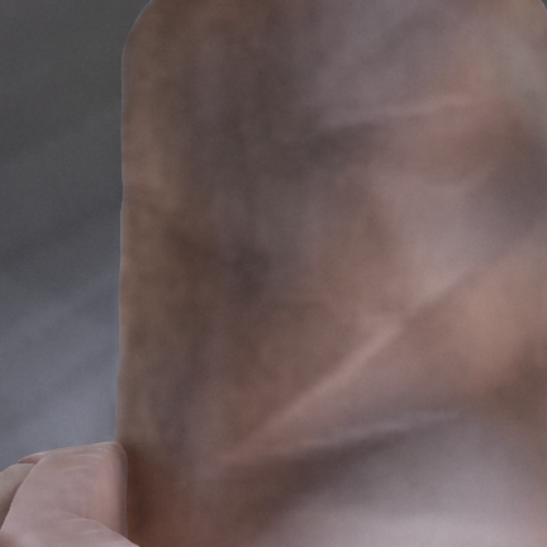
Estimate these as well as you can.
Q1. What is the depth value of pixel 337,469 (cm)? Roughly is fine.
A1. It's about 14 cm away.

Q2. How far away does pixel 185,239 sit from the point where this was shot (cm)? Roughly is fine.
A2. 16 cm from the camera.

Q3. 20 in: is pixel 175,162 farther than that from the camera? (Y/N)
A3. N

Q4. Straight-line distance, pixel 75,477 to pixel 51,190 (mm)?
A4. Close to 246 mm.

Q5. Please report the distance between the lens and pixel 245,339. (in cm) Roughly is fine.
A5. Roughly 15 cm.

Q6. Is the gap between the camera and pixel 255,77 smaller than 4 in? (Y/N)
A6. N

